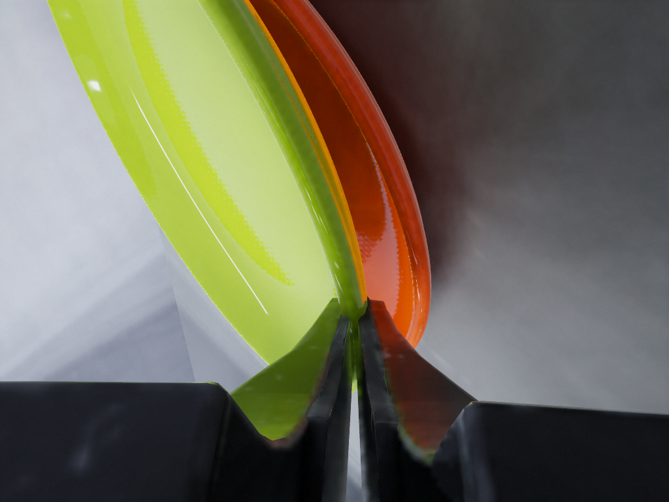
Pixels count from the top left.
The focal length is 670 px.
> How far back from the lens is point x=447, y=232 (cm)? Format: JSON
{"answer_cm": 16.7}
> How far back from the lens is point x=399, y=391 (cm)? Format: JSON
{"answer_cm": 9.1}
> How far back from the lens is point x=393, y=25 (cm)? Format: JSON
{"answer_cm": 13.8}
